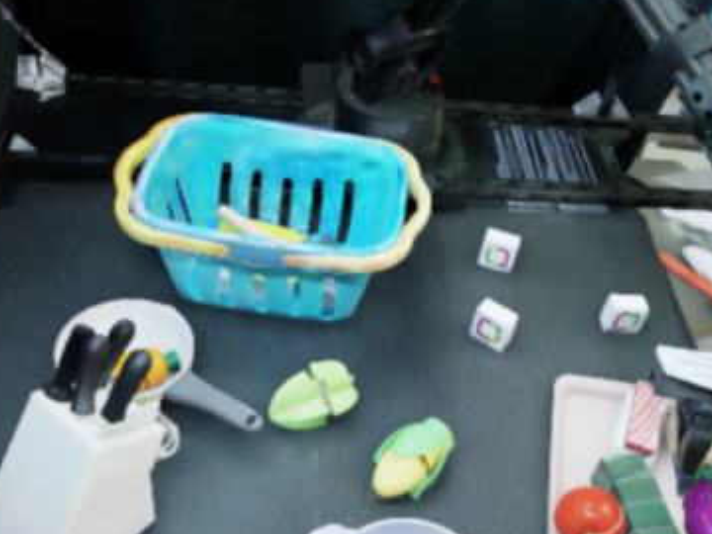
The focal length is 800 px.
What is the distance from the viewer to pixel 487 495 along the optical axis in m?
0.678

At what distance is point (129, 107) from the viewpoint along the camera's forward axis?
1039mm

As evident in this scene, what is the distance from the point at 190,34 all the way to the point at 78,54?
0.143 meters

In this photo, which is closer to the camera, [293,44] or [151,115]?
[151,115]

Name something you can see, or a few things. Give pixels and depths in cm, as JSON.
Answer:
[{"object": "blue basket", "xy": [204, 149], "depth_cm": 82.8}, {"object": "red tomato", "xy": [572, 525], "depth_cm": 61.8}, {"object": "purple eggplant", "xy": [699, 529], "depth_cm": 60.7}, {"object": "white knife block", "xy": [42, 523], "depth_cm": 54.3}]

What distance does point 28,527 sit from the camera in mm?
549

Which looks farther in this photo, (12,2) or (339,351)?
(12,2)

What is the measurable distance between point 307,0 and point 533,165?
1.185 feet

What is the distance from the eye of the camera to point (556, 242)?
36.72 inches

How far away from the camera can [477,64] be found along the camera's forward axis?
1.123m

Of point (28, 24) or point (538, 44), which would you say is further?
point (538, 44)

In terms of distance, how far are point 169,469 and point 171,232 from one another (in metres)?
0.198

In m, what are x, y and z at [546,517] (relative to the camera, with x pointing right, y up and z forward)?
(0.161, -0.211, 0.669)

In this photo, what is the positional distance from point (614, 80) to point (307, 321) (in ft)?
1.873

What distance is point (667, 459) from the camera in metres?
0.720

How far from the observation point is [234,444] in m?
0.691

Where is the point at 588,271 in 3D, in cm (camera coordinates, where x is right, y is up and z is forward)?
(26.3, -0.6, 90.1)

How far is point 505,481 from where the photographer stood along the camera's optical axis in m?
0.690
